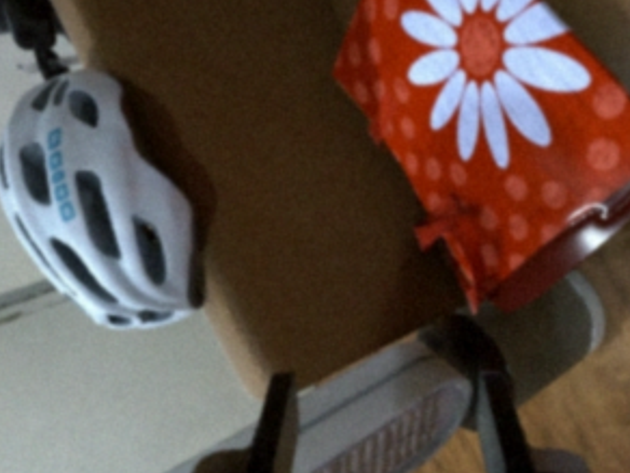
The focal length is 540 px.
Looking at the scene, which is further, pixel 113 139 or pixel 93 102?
pixel 93 102

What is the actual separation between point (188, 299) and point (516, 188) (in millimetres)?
302

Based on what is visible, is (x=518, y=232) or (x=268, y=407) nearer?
(x=268, y=407)

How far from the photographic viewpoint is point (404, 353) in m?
0.823

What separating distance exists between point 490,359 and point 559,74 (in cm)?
58.5

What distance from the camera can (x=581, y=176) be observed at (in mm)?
334

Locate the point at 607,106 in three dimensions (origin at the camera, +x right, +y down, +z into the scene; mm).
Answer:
(179, -78, 313)

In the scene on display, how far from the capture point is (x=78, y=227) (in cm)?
45.1

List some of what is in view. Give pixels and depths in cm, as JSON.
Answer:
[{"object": "white helmet", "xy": [65, 137], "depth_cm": 46.1}, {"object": "red bag", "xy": [480, 163], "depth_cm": 40.8}]

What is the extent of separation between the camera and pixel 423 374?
0.782m

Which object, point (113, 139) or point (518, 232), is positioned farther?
point (113, 139)

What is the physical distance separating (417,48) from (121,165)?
0.248 metres

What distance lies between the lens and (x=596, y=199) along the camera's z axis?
0.330m

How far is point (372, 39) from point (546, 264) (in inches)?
9.69

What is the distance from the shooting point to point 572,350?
0.902m

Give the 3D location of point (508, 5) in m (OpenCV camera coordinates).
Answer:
(0.129, -0.148, 0.352)

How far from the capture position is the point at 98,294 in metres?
0.476

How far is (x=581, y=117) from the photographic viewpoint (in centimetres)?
32.7
